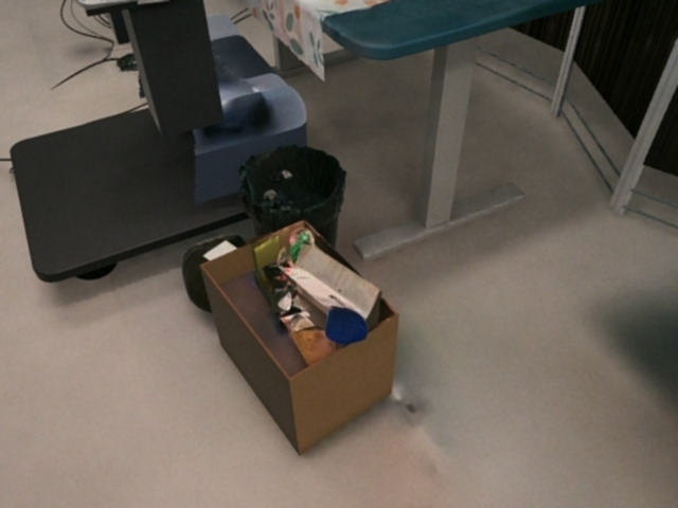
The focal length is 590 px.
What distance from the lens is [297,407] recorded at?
41.10 inches

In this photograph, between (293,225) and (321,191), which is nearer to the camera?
(293,225)

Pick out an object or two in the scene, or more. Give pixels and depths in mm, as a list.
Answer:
- cardboard box (319, 268): 1140 mm

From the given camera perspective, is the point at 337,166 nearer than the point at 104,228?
Yes

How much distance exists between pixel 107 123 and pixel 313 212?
0.91m

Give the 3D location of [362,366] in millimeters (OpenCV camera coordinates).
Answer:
(45, 213, 1106)

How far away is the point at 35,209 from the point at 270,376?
2.858 feet

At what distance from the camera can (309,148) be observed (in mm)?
1420

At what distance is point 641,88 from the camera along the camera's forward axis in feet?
4.92

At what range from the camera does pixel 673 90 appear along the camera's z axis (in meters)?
1.38

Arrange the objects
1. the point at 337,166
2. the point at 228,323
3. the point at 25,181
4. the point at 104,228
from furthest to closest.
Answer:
the point at 25,181 > the point at 104,228 > the point at 337,166 > the point at 228,323

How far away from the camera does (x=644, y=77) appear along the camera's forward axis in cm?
148.2

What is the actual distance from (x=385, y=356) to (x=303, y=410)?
0.19 meters

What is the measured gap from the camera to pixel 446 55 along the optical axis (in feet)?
4.05

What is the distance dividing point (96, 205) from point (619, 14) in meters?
1.48

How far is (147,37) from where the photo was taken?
1.12 meters

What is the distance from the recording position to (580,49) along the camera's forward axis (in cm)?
181.0

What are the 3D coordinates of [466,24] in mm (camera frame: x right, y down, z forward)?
(216, -389, 992)
